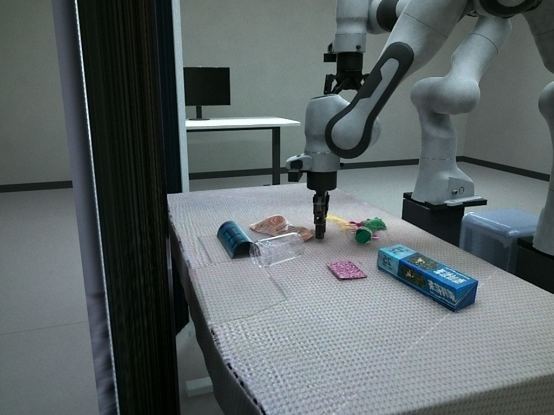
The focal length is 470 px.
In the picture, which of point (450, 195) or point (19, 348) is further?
point (19, 348)

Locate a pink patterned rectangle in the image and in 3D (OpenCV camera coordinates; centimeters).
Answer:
(348, 269), at (14.9, 13.1, 98.4)

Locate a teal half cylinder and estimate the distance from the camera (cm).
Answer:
(229, 241), 109.4 cm

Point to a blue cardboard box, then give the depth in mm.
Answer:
(429,276), 856 mm

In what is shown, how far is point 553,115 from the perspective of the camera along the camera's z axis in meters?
1.042

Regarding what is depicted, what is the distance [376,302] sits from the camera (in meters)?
0.852

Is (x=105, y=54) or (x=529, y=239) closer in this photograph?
(x=105, y=54)

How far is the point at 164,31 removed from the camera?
1.687 metres

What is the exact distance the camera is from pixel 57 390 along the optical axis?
1.733 metres

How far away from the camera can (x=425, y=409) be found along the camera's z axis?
58.6 centimetres

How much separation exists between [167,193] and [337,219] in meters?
0.760

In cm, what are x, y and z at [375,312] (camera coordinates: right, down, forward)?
(17.1, 18.3, 81.5)

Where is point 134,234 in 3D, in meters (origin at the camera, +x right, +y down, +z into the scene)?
(-0.219, 0.041, 0.721)

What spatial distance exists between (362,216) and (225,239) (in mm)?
462

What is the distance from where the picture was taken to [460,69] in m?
1.389

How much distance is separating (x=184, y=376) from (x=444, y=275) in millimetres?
1280

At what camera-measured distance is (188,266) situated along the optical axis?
101.9 centimetres

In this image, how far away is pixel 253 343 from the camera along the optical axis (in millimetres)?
718

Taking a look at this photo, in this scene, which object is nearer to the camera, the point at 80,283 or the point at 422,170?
the point at 422,170

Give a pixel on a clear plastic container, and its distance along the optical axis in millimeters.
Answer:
[268, 254], 985 millimeters

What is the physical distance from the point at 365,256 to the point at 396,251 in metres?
0.108
